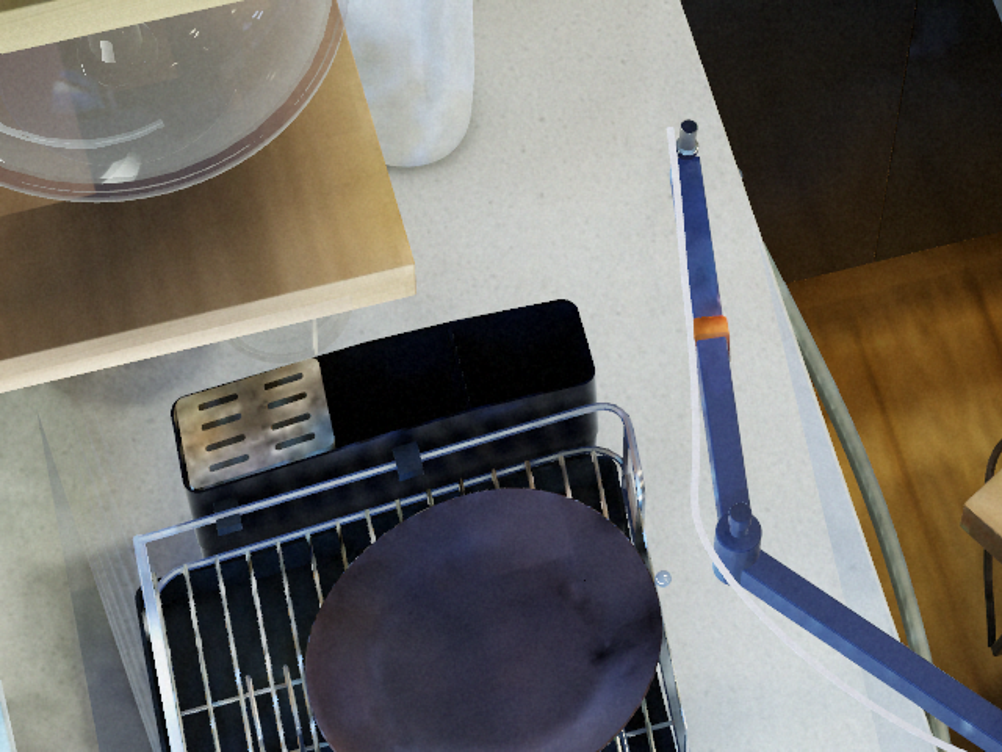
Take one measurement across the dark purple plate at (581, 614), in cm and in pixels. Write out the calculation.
True size ≈ 23.3 cm
Edge pixels: (315, 619), (662, 619)
Apparent size = 662 - 315 = 347 px
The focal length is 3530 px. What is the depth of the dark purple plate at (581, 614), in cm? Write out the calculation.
Distance = focal length · true size / apparent size = 3530 · 23.3 / 347 = 237.0 cm
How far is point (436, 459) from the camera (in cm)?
242.3
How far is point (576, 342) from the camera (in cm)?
244.3
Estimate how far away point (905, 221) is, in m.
3.486
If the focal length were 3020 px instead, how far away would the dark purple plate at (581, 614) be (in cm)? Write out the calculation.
Distance = focal length · true size / apparent size = 3020 · 23.3 / 347 = 202.8 cm
